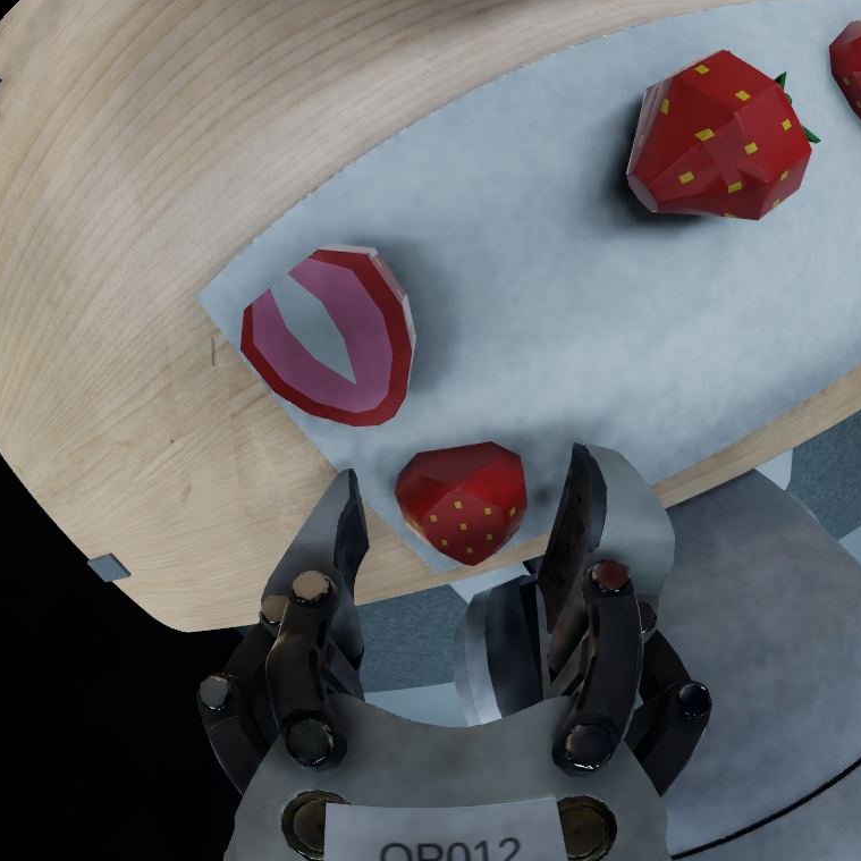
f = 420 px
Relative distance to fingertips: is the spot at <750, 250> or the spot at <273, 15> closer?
spot at <750, 250>
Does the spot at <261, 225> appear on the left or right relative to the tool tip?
left
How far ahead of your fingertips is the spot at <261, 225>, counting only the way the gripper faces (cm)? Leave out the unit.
2.1
